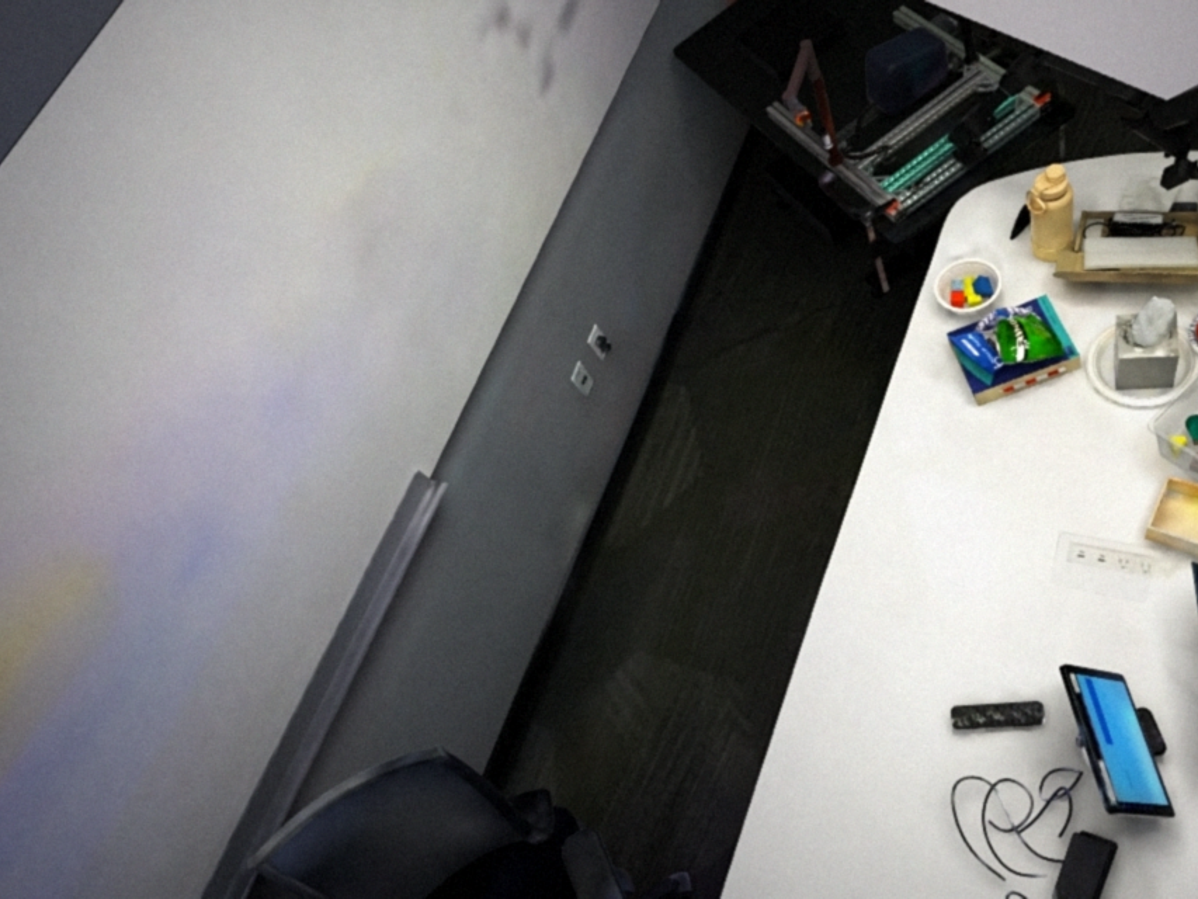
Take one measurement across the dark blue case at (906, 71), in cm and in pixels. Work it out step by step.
Physical size ≈ 17.8 cm
Edge pixels: (886, 40), (922, 95)
Size in pixels = sqrt((922 - 886)^2 + (95 - 40)^2) = 66 px
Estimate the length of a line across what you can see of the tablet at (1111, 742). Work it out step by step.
Physical size ≈ 14.3 cm
Edge pixels: (1082, 756), (1157, 723)
Size in pixels = sqrt((1157 - 1082)^2 + (756 - 723)^2) = 82 px
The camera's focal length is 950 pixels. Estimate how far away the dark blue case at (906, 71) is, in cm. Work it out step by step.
Depth = focal length * physical size / size in pixels = 950 * 17.8 / 66 = 256.2 cm
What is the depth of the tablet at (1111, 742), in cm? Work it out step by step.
Depth = focal length * physical size / size in pixels = 950 * 14.3 / 82 = 165.7 cm
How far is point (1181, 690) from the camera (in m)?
1.770
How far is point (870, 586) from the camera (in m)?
2.076
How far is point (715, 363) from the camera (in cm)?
347.8
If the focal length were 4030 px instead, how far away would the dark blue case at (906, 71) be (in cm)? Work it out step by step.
Depth = focal length * physical size / size in pixels = 4030 * 17.8 / 66 = 1086.9 cm
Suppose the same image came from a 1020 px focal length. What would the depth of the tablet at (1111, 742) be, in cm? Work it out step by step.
Depth = focal length * physical size / size in pixels = 1020 * 14.3 / 82 = 177.9 cm
